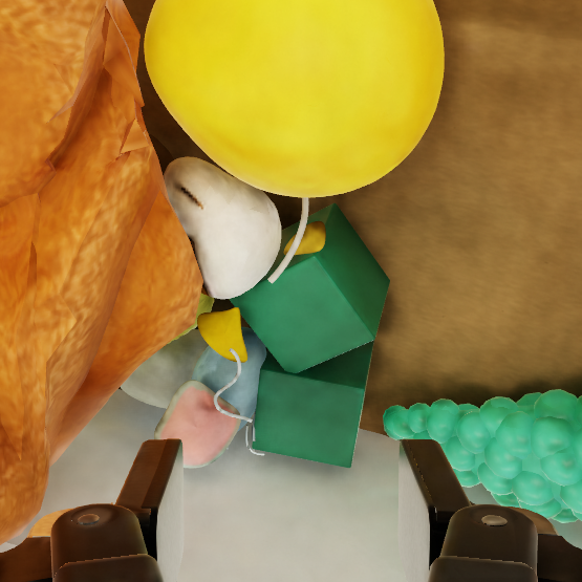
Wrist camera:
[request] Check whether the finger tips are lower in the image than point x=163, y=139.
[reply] yes
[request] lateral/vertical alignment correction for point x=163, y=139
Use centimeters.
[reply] 3.5 to the left, 6.2 up
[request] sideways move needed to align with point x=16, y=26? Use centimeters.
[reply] 5.0 to the left
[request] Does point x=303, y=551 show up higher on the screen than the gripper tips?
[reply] no
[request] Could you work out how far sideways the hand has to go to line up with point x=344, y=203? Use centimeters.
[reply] 1.6 to the right
